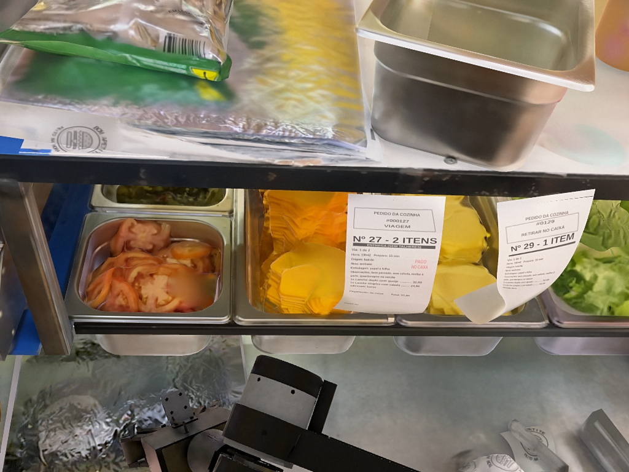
* **camera range to the steel tomato pan @ (x=188, y=228):** 85 cm
* **depth reading for the rack @ (x=578, y=165):** 57 cm
* **camera depth of point (x=198, y=30):** 56 cm
* **estimated depth of point (x=85, y=93):** 56 cm
* **straight-line distance the steel tomato pan @ (x=188, y=228) to the rack @ (x=578, y=165):** 48 cm
* **depth to point (x=602, y=274):** 85 cm
